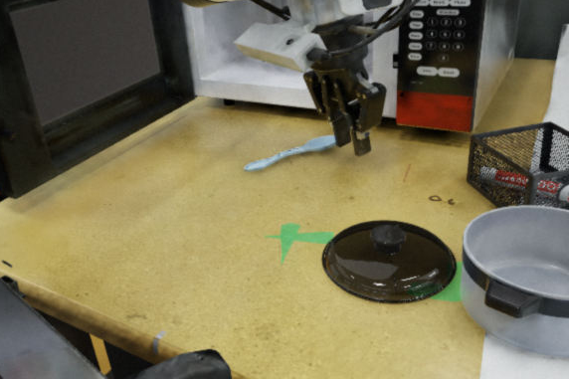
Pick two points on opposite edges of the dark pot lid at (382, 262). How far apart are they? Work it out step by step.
True size ≈ 12.2 cm
Endpoints: (322, 262), (456, 262)
Apparent size = 456 − 322 = 134 px
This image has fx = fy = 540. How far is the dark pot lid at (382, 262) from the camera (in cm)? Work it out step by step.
Distance from the camera = focal length × true size / apparent size = 540 × 12.2 / 134 = 49.2 cm
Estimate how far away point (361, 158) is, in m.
0.726
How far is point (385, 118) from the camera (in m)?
0.841
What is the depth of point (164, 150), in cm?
81.0
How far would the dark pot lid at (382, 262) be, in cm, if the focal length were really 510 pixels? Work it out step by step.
Distance from the camera = focal length × true size / apparent size = 510 × 12.2 / 134 = 46.4 cm
